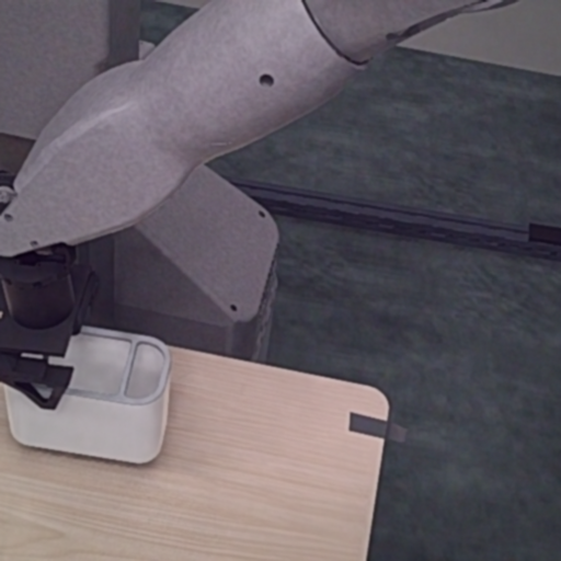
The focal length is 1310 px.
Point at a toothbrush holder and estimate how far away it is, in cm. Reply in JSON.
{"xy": [123, 442], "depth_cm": 124.1}
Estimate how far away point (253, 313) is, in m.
1.786
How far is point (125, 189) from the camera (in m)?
0.983
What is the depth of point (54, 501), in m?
1.257
